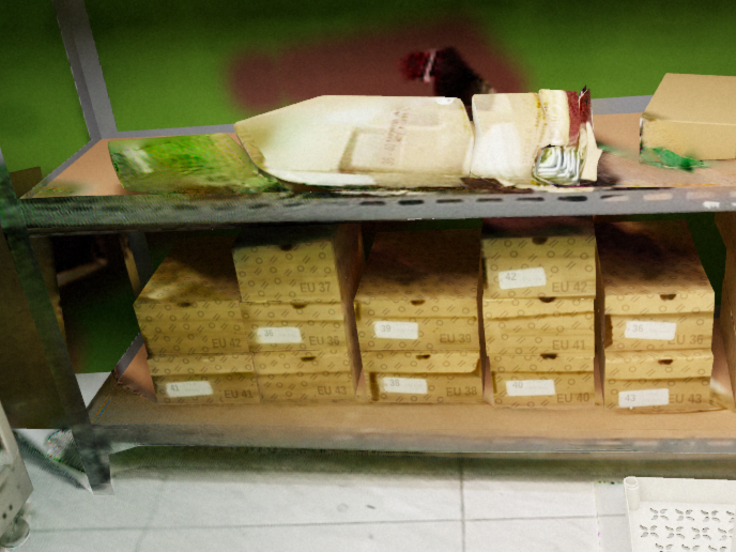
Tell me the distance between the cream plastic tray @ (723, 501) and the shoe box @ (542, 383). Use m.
0.31
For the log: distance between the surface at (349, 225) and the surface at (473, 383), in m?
0.33
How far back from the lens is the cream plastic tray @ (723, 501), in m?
1.29
